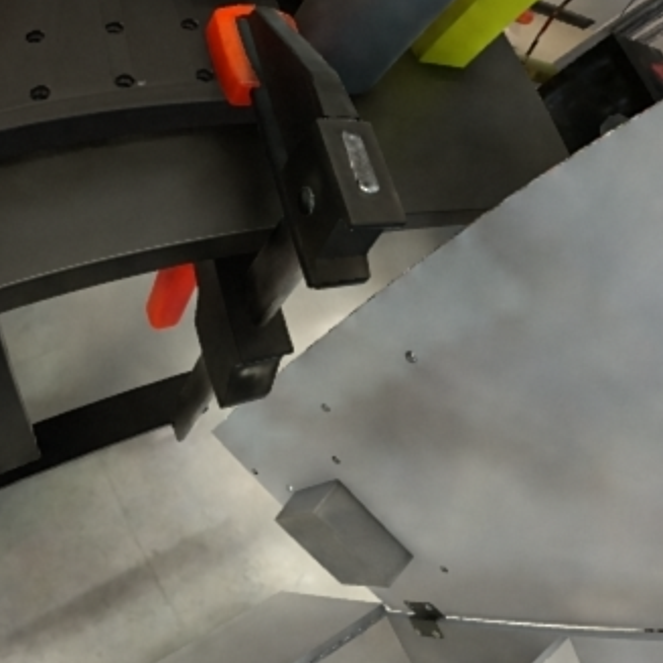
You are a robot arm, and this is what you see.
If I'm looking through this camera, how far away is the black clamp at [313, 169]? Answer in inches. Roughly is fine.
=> around 5 in
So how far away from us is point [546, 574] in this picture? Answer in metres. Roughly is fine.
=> around 0.29 m
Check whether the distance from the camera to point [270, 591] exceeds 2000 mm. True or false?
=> false
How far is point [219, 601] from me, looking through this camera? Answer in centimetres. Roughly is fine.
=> around 77 cm
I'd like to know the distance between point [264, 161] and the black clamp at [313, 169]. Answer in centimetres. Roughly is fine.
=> around 5 cm
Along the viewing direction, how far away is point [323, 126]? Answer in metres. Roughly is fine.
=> around 0.13 m
